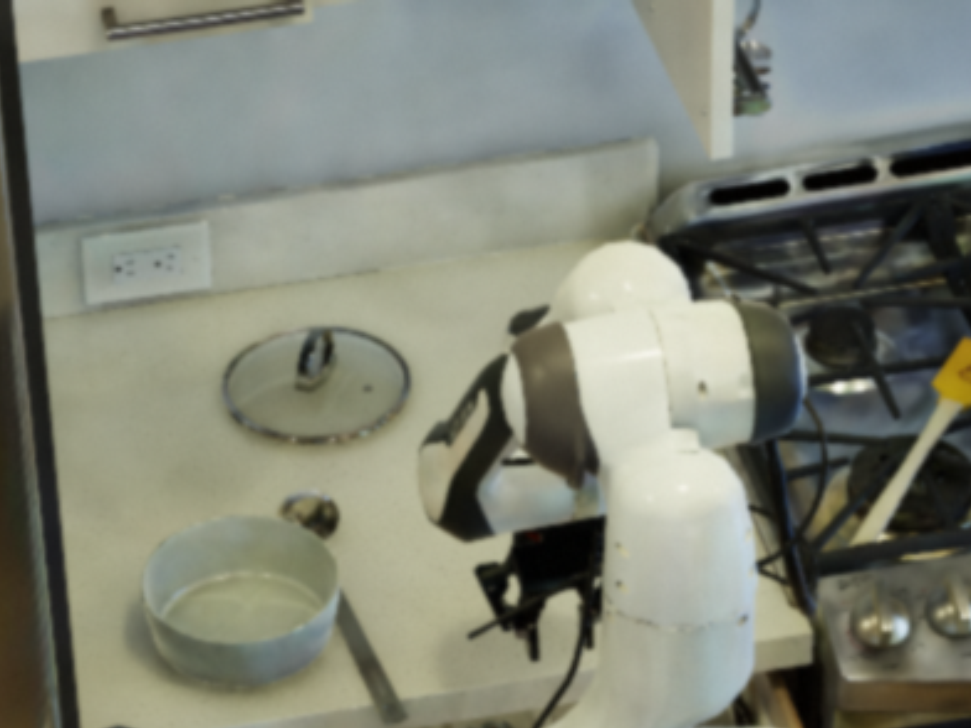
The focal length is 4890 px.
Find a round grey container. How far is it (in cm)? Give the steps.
Pixel: (239, 632)
Opposite edges: (144, 601), (338, 601)
Apparent span = 338 - 144 = 194 px
Physical span ≈ 17.9 cm
Depth = focal length · physical span / apparent span = 4890 · 17.9 / 194 = 451.2 cm
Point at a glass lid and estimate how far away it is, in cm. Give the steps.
Pixel: (308, 407)
Opposite edges: (220, 386), (411, 386)
Apparent span = 411 - 220 = 191 px
Physical span ≈ 18.1 cm
Depth = focal length · physical span / apparent span = 4890 · 18.1 / 191 = 463.4 cm
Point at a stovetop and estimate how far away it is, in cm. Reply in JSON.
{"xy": [677, 246], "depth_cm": 472.9}
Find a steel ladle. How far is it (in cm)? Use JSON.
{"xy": [365, 650], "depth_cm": 433.6}
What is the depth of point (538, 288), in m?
4.757
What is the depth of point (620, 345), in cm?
349.1
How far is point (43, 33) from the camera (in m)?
4.174
